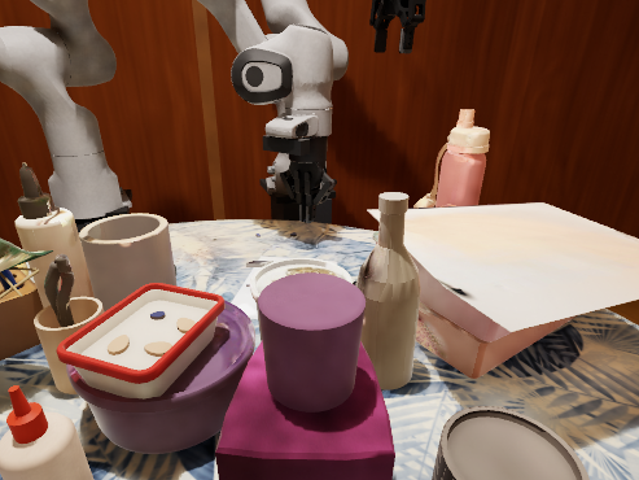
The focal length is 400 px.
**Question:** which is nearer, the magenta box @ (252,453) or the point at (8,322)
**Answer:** the magenta box @ (252,453)

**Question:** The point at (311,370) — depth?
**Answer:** about 11.4 inches

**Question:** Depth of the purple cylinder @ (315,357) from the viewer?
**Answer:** about 11.2 inches

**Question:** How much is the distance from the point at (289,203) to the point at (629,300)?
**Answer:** about 32.0 inches

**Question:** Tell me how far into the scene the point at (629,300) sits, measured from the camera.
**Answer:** about 14.5 inches

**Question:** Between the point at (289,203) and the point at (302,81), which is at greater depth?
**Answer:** the point at (289,203)

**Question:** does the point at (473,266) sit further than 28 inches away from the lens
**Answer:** nope

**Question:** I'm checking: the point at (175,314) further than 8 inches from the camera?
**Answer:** yep

